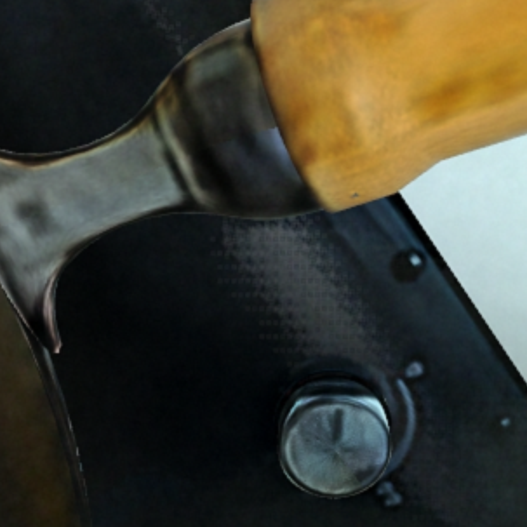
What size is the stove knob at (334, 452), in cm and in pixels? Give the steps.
Actual size ≈ 4.3 cm
Edges: (334, 377), (334, 496)
Size in the image = 496 - 377 = 119 px
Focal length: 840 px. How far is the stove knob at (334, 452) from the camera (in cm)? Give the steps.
Distance = focal length × actual size / size in the image = 840 × 4.3 / 119 = 30.4 cm
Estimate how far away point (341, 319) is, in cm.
30.3
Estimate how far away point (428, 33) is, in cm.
9.7
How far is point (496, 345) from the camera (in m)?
0.305
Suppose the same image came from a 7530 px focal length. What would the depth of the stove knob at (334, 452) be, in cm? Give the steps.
Distance = focal length × actual size / size in the image = 7530 × 4.3 / 119 = 272.1 cm
